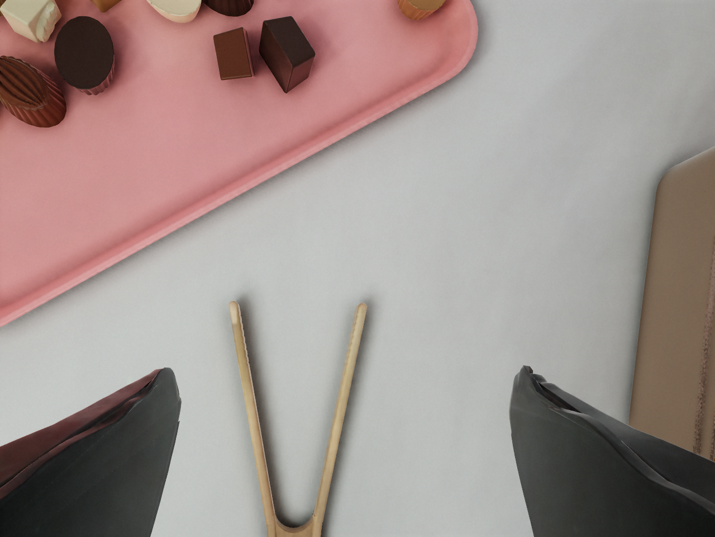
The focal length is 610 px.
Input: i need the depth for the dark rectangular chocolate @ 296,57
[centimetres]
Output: The dark rectangular chocolate @ 296,57 sits about 29 centimetres away.
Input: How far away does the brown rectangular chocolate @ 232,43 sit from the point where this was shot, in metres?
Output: Close to 0.29 metres.
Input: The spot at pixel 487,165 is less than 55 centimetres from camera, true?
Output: yes
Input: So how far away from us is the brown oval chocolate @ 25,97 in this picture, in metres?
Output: Roughly 0.28 metres.
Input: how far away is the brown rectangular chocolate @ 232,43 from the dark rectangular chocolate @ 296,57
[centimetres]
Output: Roughly 3 centimetres in a straight line.
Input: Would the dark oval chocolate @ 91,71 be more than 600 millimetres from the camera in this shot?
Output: no
